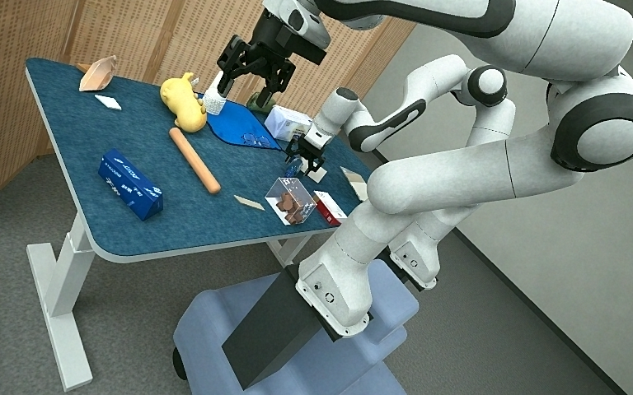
the camera and the pinkish-beige container @ x=100, y=71 less than 2.3 meters apart? yes
Depth estimate for the light tan wooden rod @ x=209, y=179, please. In m, please. 0.881 meters, roughly.
Determine whether the yellow animal toy @ x=188, y=118 is positioned at a distance of less than 2 meters from the camera. yes
Find the distance between pixel x=459, y=93 and the camera. In m, please. It's roughly 1.084 meters from the lens.
How far is the pinkish-beige container @ x=100, y=71 located from the light tan wooden rod @ x=209, y=179 in m? Looks like 0.423 meters.
If you measured from the camera, would pixel x=75, y=245 or the dark blue box @ x=127, y=186 be closer? Looks like the dark blue box @ x=127, y=186.
In terms of distance to the camera, which is greater: pixel x=11, y=235 or pixel x=457, y=82? I'd go with pixel x=11, y=235.
